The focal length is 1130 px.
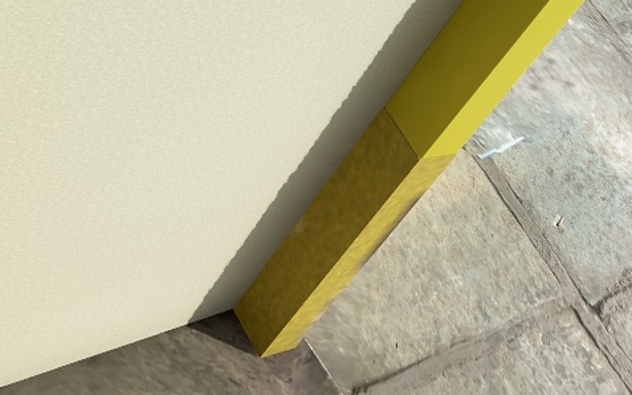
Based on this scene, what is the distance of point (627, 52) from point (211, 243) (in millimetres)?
1823

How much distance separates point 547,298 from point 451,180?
0.961ft

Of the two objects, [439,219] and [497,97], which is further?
[439,219]

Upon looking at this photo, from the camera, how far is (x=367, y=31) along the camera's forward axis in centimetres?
115.6

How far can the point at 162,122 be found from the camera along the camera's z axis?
1.073 meters

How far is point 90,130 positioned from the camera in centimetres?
101.3

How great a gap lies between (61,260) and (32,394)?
272 mm

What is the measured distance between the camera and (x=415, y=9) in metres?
1.177

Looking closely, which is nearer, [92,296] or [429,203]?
[92,296]

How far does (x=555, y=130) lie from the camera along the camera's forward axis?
247.5 cm

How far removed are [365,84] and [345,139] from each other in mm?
113

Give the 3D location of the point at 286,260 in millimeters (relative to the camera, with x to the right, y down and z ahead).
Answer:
(-39, 84, 1506)

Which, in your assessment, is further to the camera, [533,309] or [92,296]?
[533,309]

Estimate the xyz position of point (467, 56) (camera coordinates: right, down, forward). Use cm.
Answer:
(16.5, -15.4, 122.3)

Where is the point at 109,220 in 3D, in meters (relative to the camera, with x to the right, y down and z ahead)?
(-0.213, 0.024, 1.176)

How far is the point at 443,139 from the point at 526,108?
124.2 cm

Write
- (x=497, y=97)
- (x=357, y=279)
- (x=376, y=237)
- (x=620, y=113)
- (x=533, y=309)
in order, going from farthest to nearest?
(x=620, y=113) → (x=533, y=309) → (x=357, y=279) → (x=376, y=237) → (x=497, y=97)

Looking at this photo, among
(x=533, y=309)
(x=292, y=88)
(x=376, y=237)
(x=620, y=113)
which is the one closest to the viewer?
(x=292, y=88)

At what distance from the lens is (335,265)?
1437 millimetres

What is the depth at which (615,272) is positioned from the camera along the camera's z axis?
7.475ft

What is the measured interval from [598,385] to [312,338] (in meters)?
0.611

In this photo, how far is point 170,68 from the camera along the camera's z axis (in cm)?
100.3

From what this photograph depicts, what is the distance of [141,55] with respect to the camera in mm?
960
